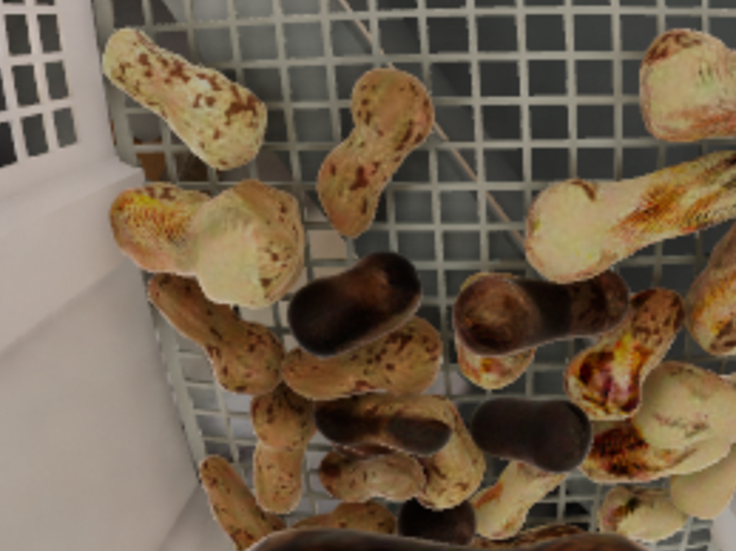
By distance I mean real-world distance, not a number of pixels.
### What's the distance between pixel (652, 393) and pixel (586, 220)? Tell me briefly.
Pixel (652, 393) and pixel (586, 220) are 83 mm apart.

### Does the camera see pixel (191, 328) from a shorter distance than pixel (586, 220)? Return a boolean.
False

### Determine whether pixel (174, 379) or the brown elongated food at (359, 424) is closer to the camera. Answer in a sentence.
Between pixel (174, 379) and the brown elongated food at (359, 424), the lens is nearest to the brown elongated food at (359, 424).

